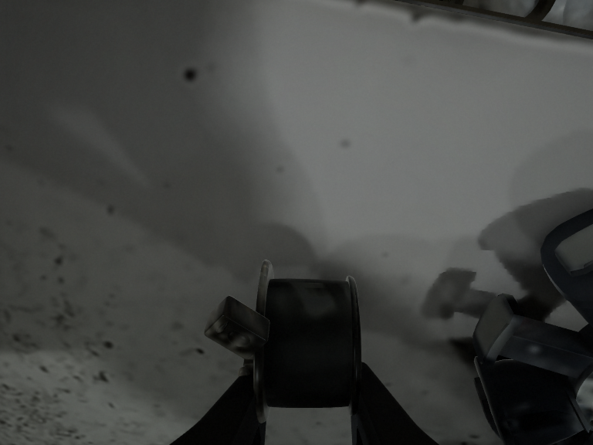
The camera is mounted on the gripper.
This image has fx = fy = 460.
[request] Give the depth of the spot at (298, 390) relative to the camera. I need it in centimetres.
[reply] 9.5 cm
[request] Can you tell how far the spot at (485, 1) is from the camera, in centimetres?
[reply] 65.4 cm
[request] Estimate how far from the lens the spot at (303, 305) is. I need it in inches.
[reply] 3.8 in
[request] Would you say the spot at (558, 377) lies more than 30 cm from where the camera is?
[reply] no
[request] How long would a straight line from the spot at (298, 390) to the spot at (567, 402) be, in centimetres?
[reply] 7.6 cm
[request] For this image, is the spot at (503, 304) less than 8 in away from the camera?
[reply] yes
